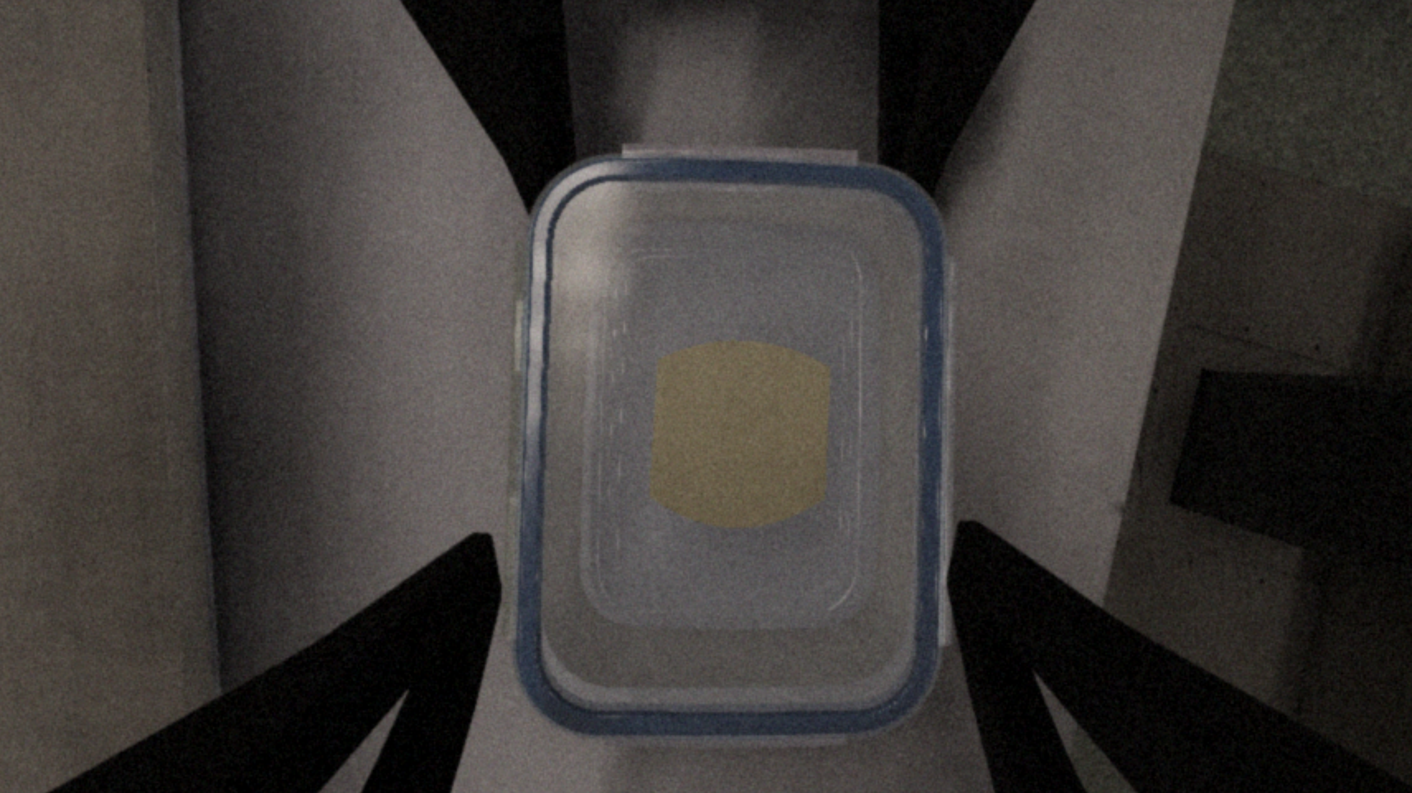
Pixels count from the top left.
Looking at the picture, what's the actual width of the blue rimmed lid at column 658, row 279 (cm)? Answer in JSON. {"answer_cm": 9.2}
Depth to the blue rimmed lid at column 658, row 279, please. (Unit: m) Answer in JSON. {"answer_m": 0.140}
